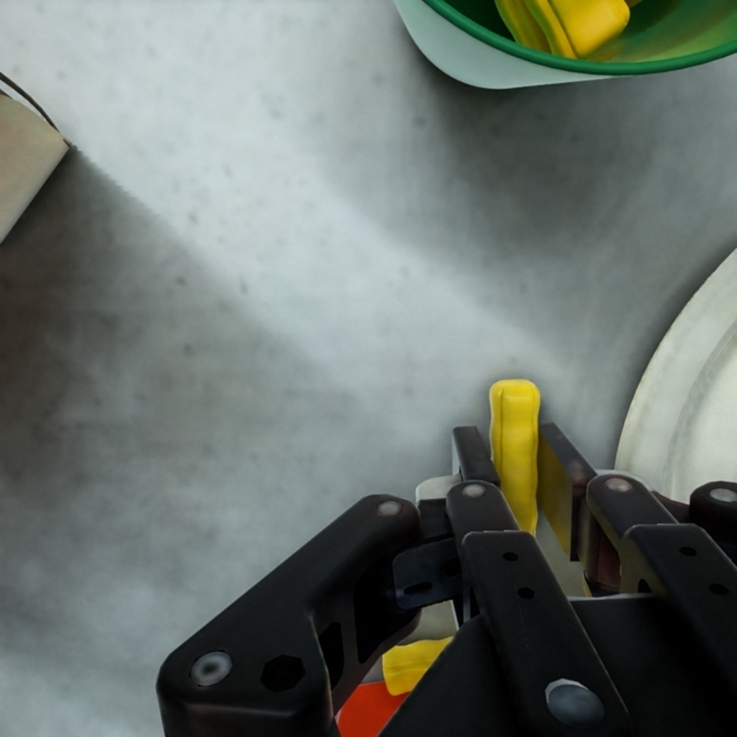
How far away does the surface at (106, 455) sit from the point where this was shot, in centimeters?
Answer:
17.3 centimeters.
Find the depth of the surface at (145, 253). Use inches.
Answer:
6.2 inches.
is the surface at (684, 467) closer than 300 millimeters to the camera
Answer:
Yes.
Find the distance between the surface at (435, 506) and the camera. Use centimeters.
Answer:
12.7 centimeters.
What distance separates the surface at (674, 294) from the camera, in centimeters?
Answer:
15.8 centimeters.
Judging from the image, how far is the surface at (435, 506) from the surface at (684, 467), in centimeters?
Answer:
8.6 centimeters.
